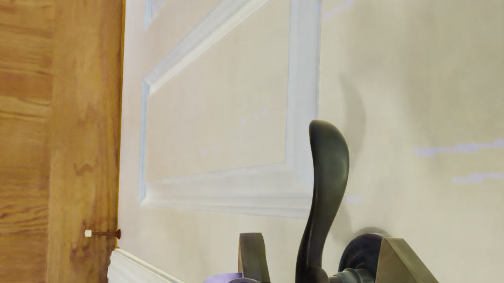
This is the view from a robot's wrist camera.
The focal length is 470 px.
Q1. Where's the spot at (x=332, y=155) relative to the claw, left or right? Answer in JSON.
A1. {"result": "right"}

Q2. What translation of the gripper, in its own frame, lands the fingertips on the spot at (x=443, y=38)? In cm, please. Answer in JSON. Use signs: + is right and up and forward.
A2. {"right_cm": 8.6, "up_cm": 7.6, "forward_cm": 12.2}

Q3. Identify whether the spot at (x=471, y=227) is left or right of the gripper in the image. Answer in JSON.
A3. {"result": "right"}

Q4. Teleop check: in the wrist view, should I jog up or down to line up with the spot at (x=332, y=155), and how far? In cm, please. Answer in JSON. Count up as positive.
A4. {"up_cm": 1.3}

